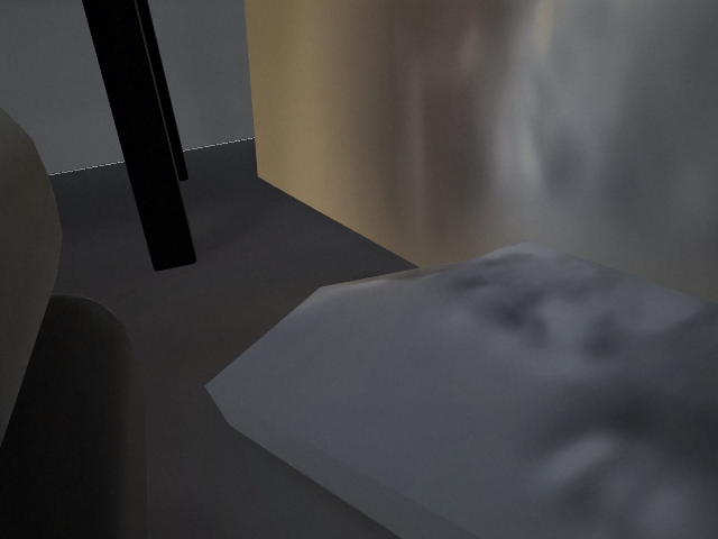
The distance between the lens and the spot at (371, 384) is 275 mm.
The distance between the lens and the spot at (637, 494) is 186 mm.
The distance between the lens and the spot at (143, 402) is 245 mm.
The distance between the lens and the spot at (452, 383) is 260 mm.
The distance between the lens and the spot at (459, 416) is 245 mm.
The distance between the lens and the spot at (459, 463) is 227 mm.
